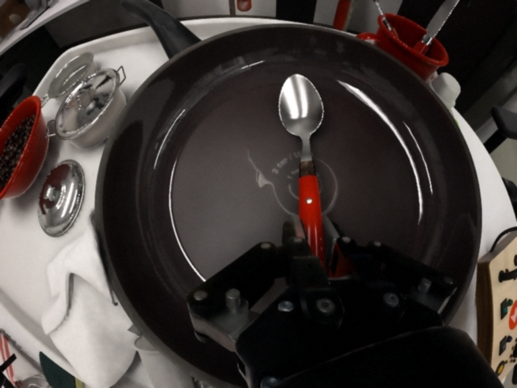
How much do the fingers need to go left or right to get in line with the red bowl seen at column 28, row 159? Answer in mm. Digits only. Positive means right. -309
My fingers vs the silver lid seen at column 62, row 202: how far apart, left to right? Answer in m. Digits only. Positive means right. -0.248
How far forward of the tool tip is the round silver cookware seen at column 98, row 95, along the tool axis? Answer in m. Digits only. 0.051
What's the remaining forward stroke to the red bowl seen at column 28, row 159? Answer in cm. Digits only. 0.7
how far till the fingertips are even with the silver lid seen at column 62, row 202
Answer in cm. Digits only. 0.7
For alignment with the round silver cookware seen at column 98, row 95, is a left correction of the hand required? Yes.
